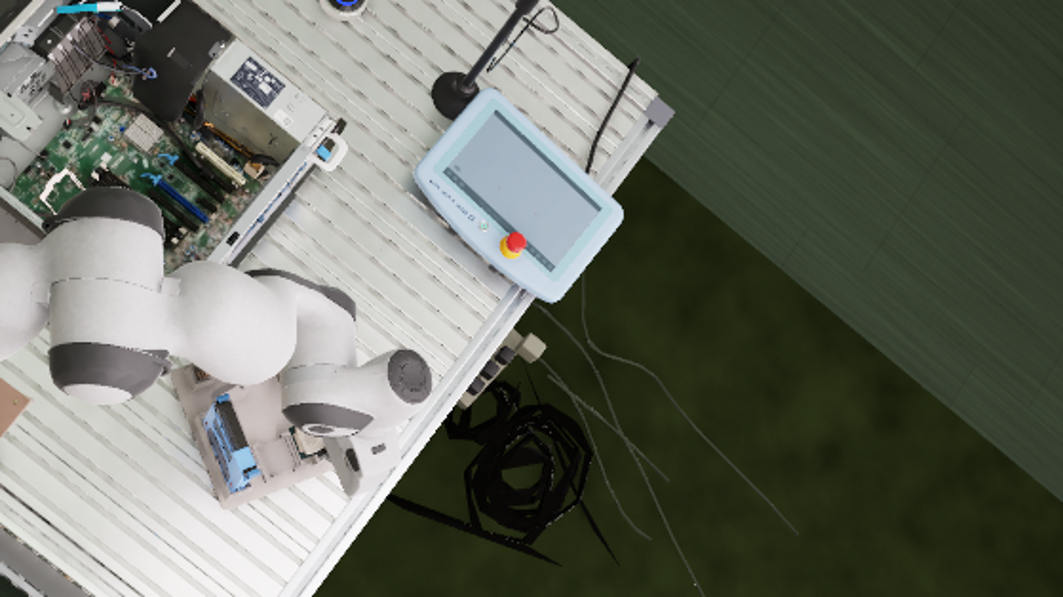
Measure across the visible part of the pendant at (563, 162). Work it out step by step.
Physical size ≈ 29.3 cm
Opposite edges: (480, 91), (623, 214)
Apparent size = √((623 - 480)² + (214 - 91)²) = 189 px
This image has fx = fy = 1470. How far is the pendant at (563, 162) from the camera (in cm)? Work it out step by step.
Distance from the camera = focal length × physical size / apparent size = 1470 × 29.3 / 189 = 227.9 cm
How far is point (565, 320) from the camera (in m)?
3.123
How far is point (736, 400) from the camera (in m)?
3.188
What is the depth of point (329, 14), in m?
2.277
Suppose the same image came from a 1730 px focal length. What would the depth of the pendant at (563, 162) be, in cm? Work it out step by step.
Distance from the camera = focal length × physical size / apparent size = 1730 × 29.3 / 189 = 268.2 cm
